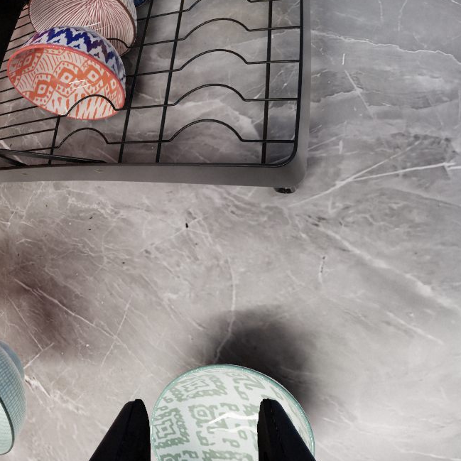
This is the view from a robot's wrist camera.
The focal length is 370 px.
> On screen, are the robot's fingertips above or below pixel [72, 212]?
Below
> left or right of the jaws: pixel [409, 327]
Right
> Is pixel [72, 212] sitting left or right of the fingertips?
Left
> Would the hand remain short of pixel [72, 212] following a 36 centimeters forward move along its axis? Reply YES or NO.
NO
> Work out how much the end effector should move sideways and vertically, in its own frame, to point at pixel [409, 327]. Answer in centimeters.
15.0 centimeters to the right, 7.9 centimeters down
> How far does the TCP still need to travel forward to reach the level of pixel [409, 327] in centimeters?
12.6 centimeters
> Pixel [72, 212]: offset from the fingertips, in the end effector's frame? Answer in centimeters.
14.0 centimeters to the left, 4.3 centimeters down, 26.9 centimeters forward
